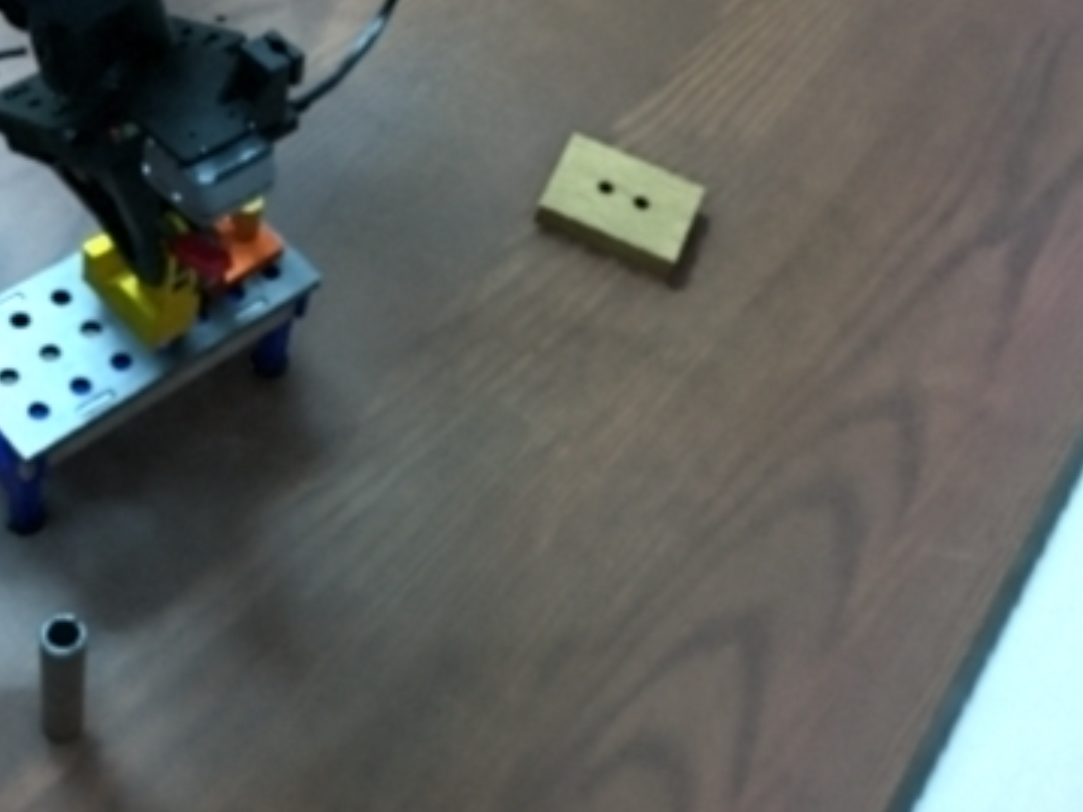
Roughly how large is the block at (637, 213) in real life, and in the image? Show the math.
Real span ≈ 9.1 cm
Endpoints: (552, 177), (687, 235)
Span in pixels = sqrt((687 - 552)^2 + (235 - 177)^2) = 147 px
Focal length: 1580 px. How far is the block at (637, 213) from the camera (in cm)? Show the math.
Distance from the camera = focal length * real span / span in pixels = 1580 * 9.1 / 147 = 97.8 cm
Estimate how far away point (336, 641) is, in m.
0.801
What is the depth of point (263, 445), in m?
0.860
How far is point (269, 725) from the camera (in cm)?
76.9
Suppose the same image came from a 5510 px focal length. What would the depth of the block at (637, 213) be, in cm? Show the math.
Distance from the camera = focal length * real span / span in pixels = 5510 * 9.1 / 147 = 341.1 cm
